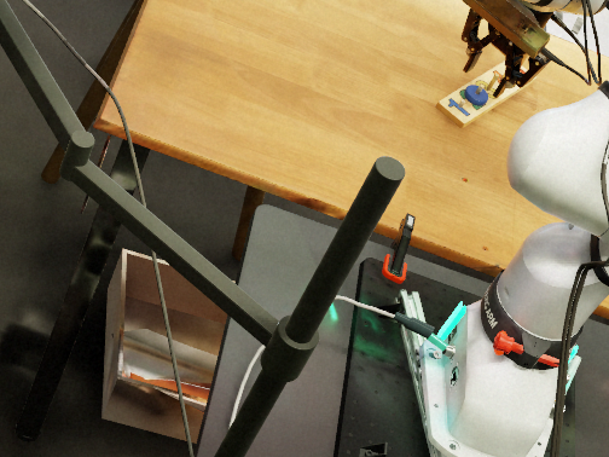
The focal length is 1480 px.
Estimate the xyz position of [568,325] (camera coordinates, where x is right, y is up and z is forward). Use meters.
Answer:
(0.299, -0.110, 1.677)

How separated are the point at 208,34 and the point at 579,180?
30.88 inches

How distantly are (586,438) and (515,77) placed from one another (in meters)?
0.582

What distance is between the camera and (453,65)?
7.608 ft

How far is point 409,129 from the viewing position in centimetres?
217.1

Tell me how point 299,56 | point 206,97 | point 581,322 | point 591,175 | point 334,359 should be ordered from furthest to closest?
point 299,56 → point 206,97 → point 334,359 → point 581,322 → point 591,175

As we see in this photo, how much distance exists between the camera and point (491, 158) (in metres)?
2.193

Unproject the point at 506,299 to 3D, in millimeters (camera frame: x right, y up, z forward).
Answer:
(232, -81, 1692)

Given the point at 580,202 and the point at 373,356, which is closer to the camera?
the point at 580,202

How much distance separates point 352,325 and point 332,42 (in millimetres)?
563

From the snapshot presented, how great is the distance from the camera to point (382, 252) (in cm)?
197.2

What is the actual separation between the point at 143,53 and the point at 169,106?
10.5 centimetres

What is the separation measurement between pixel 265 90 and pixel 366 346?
1.535 ft

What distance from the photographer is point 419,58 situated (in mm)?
2300

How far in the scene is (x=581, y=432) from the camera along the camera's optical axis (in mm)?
1877

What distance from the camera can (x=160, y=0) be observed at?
217.2 centimetres

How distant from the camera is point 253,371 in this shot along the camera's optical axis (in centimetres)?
175.6

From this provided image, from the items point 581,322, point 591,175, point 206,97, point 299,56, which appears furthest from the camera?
point 299,56

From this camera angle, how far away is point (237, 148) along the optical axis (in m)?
2.015

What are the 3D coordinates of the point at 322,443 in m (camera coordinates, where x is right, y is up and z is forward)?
(0.020, -0.249, 1.720)

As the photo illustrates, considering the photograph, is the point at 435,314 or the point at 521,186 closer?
the point at 521,186

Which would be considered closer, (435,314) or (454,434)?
(454,434)

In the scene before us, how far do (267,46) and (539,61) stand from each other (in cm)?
39.9
